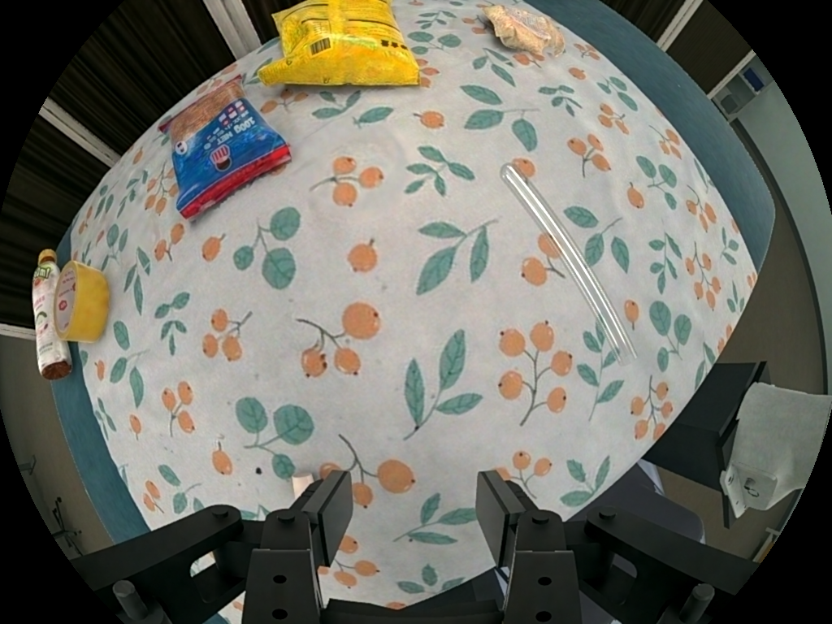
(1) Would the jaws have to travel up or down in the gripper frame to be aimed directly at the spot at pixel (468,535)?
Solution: Down.
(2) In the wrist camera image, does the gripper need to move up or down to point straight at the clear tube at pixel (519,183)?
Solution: Up.
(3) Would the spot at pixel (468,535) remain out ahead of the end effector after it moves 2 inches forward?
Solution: Yes.
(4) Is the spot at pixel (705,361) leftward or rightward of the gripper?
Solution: Right.
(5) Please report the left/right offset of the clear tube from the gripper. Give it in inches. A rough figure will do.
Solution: Right: 3 inches.
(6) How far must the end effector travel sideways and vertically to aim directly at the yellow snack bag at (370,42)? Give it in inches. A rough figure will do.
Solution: Left: 2 inches, up: 14 inches.
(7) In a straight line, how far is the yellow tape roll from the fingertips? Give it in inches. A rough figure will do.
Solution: About 16 inches.
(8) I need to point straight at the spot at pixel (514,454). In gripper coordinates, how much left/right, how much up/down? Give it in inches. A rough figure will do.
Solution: Right: 3 inches, down: 1 inch.
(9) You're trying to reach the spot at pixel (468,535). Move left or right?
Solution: Right.
